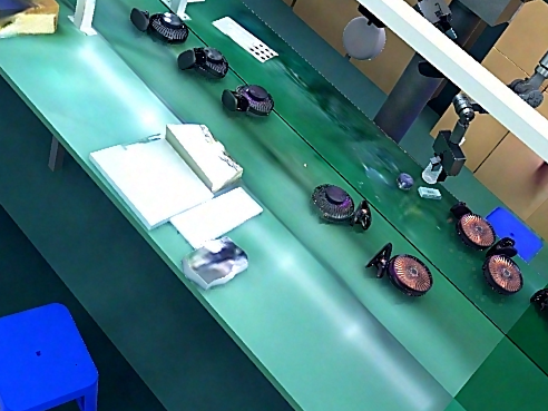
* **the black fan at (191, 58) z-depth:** 221 centimetres
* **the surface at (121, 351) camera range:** 223 centimetres
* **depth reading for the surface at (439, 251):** 214 centimetres
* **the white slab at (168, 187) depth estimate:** 182 centimetres
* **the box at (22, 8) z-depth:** 200 centimetres
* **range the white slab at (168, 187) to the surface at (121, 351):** 77 centimetres
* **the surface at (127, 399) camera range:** 212 centimetres
